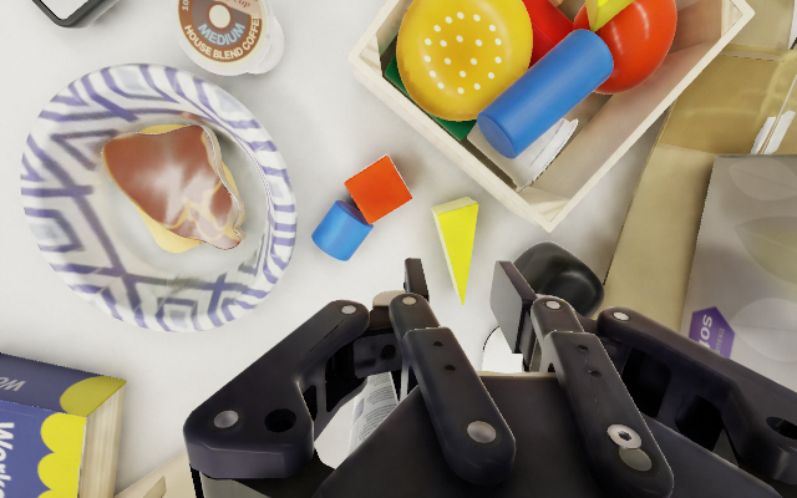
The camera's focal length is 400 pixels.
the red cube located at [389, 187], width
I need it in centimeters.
3.0 centimeters or so.
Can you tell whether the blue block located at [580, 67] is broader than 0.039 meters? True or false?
False
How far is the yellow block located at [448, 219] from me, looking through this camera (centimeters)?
The yellow block located at [448, 219] sits about 23.3 centimeters away.
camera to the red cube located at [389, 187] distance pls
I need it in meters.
Looks like 0.228 meters.
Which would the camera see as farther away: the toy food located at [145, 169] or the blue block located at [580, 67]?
The toy food is further.
